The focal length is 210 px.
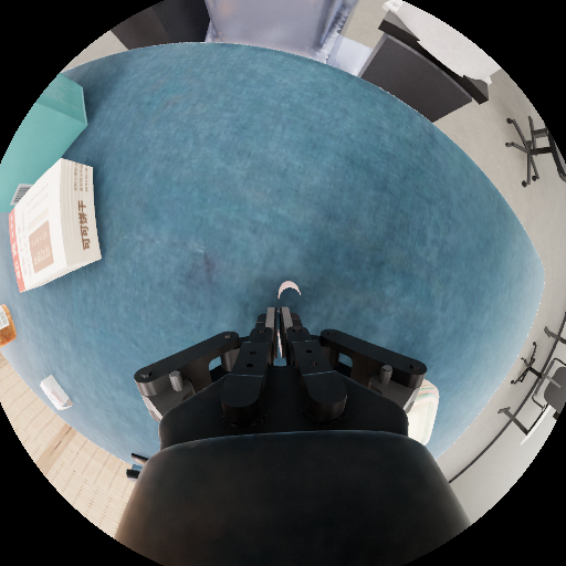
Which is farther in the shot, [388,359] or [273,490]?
[388,359]

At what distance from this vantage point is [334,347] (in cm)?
10.0

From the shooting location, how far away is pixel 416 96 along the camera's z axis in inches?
7.22

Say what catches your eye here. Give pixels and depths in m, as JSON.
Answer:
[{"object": "cookie box", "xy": [59, 203], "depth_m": 0.094}]

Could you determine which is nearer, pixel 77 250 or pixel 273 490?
pixel 273 490

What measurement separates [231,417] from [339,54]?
2.759ft

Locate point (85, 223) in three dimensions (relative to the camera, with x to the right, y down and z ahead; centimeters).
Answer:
(-18.2, -5.5, 12.9)

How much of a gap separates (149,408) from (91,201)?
197 mm

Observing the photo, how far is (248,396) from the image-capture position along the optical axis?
0.180 feet

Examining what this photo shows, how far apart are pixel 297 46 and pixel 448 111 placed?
10.50 inches

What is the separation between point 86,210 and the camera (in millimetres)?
129

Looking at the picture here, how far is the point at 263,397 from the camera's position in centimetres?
6.5

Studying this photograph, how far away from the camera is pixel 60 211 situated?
96 millimetres

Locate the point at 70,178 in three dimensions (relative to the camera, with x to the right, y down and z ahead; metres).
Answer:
(-0.187, -0.092, 0.101)

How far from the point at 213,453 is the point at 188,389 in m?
0.063

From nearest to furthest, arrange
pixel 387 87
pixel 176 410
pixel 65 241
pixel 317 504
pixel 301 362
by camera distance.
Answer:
pixel 317 504
pixel 176 410
pixel 301 362
pixel 65 241
pixel 387 87

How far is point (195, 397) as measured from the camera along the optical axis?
62 millimetres

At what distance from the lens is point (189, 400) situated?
0.060 metres
